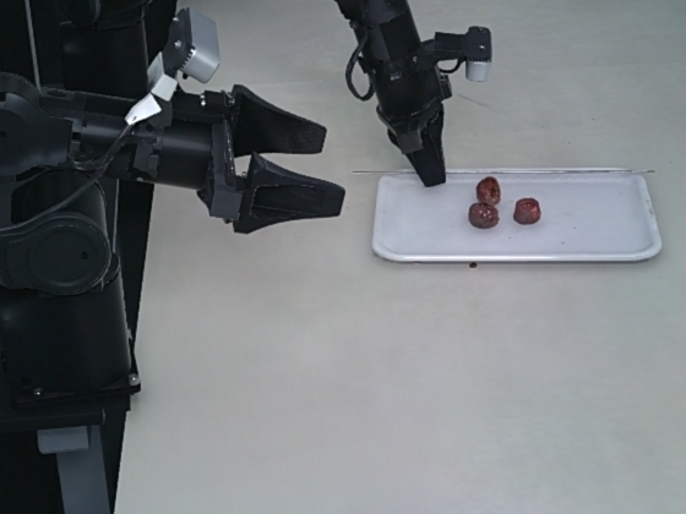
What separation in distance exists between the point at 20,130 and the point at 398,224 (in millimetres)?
489

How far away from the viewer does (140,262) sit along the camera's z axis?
3.043m

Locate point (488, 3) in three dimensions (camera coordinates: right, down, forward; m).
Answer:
(0.195, -0.342, 2.038)

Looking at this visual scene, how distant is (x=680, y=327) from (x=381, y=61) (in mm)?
377

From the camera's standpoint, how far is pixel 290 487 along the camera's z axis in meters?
1.061

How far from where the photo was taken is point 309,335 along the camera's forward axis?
1.251 meters

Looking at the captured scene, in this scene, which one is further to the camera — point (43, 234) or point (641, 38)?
point (641, 38)

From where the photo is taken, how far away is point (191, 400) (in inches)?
45.96

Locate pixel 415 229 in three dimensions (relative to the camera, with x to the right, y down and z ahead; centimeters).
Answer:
(6.8, -2.6, 141.5)

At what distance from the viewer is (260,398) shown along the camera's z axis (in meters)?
1.167

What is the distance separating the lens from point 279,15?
6.625 ft

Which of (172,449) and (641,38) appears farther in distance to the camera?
(641,38)

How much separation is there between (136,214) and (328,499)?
225.6 centimetres

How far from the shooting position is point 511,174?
1.506m

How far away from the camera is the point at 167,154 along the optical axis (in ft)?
3.446

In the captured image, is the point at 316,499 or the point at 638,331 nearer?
the point at 316,499

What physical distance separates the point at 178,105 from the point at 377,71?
15.65 inches
